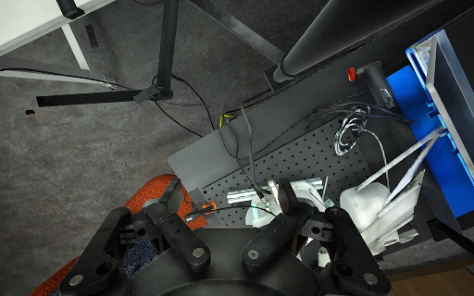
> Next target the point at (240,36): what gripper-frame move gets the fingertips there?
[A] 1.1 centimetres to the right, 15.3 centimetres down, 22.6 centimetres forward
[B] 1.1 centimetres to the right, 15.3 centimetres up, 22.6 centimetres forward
[B]
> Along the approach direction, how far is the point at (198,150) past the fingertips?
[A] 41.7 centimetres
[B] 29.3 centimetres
[A]
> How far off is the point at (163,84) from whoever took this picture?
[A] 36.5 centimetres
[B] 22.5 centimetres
[A]
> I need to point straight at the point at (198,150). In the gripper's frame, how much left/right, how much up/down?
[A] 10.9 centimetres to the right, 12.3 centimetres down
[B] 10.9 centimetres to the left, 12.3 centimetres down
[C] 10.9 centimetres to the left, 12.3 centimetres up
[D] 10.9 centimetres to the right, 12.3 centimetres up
[B]
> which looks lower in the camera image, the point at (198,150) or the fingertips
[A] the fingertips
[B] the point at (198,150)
[A]
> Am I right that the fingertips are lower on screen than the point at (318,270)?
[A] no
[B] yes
[A]
